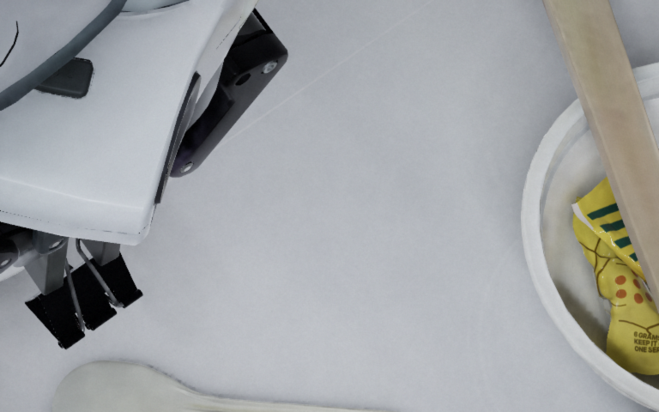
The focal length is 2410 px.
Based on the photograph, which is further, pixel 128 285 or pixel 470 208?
pixel 470 208

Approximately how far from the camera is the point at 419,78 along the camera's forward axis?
0.99 metres

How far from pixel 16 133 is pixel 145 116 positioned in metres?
0.03

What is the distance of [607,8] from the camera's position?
3.085 feet

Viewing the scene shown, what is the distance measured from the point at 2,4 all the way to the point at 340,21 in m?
0.52

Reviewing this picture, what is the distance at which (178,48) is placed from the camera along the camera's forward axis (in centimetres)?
57.2

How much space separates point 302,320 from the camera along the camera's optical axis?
0.93 meters

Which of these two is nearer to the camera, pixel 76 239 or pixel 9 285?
pixel 76 239

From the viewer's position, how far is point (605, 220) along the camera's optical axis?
93.8 cm

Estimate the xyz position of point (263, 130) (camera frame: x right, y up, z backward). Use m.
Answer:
(-0.026, 0.030, -0.966)

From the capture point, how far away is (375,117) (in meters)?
0.98

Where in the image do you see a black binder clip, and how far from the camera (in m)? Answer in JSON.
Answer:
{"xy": [69, 329], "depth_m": 0.784}

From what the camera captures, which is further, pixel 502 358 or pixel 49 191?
pixel 502 358

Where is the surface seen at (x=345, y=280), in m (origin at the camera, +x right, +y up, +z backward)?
(0.006, -0.029, -0.940)

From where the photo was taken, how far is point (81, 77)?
566mm

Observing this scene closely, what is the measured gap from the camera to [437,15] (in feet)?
3.29

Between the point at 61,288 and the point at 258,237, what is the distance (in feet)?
0.57

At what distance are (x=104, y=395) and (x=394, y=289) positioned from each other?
0.407ft
